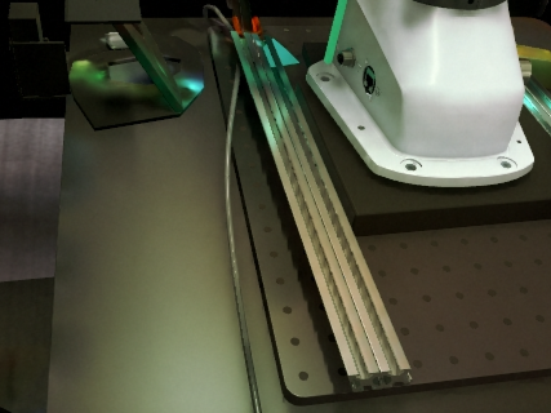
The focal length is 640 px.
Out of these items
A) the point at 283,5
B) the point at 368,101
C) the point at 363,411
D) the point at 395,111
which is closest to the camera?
the point at 363,411

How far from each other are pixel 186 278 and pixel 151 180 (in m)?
0.110

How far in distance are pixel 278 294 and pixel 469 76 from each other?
21.6 centimetres

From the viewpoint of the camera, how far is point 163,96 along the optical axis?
2.000ft

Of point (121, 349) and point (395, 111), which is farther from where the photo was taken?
point (395, 111)

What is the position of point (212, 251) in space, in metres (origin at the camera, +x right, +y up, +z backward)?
(-0.048, -0.034, -0.480)

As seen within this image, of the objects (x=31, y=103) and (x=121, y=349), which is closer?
(x=121, y=349)

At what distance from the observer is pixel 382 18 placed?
0.501m

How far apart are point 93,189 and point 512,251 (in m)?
0.337

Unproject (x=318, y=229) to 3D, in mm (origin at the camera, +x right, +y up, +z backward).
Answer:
(30, -16, -453)

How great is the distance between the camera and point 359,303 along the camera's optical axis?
0.411 meters

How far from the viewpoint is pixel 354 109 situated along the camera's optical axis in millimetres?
542

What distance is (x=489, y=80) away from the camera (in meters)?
0.480

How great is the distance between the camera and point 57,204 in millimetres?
1668

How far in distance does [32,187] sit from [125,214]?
132.2cm

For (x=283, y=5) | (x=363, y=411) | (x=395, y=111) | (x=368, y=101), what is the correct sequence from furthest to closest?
(x=283, y=5)
(x=368, y=101)
(x=395, y=111)
(x=363, y=411)

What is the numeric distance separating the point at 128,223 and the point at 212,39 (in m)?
0.276

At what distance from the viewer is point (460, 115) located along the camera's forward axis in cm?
47.9

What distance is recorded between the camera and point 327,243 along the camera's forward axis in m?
0.445

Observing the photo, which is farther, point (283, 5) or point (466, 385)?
point (283, 5)

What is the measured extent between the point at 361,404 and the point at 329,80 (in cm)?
29.6

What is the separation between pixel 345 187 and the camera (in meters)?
0.490

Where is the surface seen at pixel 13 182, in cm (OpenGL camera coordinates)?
(-71.0, 6.5, -170.9)
